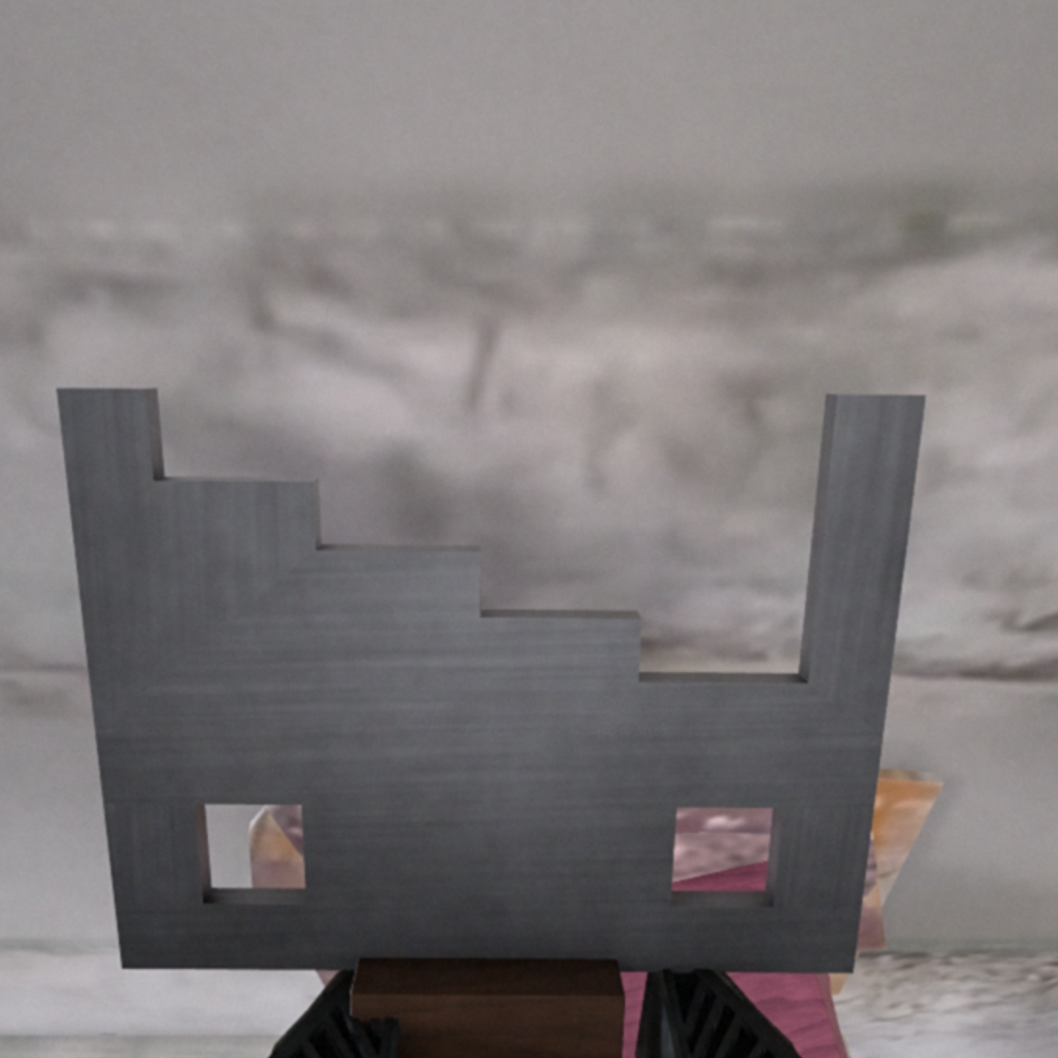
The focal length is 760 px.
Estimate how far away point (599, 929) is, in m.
0.098
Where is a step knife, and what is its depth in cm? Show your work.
Pixel: (330, 669)
Endpoints: (97, 753), (879, 759)
Apparent size = √((879 - 97)² + (759 - 753)²) = 782 px
Real size ≈ 9.6 cm
Depth = focal length · real size / apparent size = 760 · 9.6 / 782 = 9.3 cm
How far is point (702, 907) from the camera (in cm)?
9.7
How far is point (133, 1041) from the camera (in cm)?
29.4
